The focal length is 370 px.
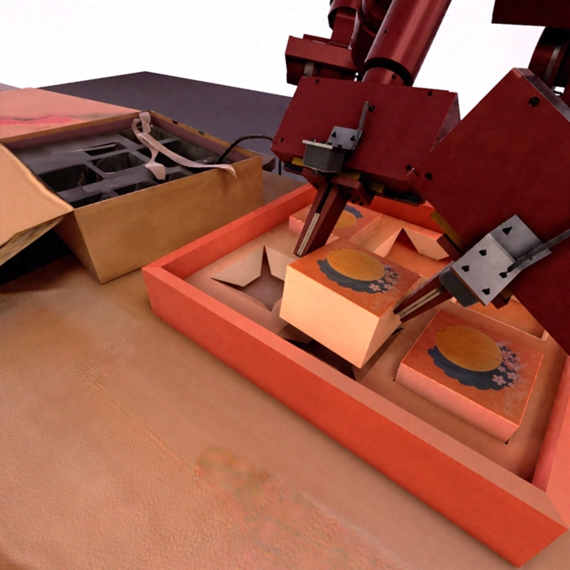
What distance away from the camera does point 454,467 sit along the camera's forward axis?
0.220 meters

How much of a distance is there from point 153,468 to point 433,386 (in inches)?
8.39

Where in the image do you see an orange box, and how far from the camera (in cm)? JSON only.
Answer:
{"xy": [496, 387], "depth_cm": 26.7}

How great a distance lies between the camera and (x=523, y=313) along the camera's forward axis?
1.333 ft

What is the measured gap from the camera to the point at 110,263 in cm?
43.2

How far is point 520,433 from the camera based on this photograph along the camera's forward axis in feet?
0.861

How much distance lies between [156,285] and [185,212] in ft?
0.480

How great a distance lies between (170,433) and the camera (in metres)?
0.294

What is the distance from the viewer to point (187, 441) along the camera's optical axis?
0.947ft

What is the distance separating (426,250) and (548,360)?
206 mm

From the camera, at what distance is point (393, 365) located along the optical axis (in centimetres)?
30.9

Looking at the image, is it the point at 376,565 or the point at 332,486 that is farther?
the point at 332,486

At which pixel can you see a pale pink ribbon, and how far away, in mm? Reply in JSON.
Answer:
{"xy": [146, 125], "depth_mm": 665}

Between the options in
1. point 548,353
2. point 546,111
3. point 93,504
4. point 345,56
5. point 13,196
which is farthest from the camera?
point 345,56

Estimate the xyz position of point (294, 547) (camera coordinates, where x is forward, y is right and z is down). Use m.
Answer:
(0.235, 0.006, 0.165)

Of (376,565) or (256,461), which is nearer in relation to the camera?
(376,565)

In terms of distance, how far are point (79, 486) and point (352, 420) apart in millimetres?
197

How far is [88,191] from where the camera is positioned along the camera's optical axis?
0.479 metres

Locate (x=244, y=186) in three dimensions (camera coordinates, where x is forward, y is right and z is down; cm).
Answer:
(52.1, -5.7, -13.7)
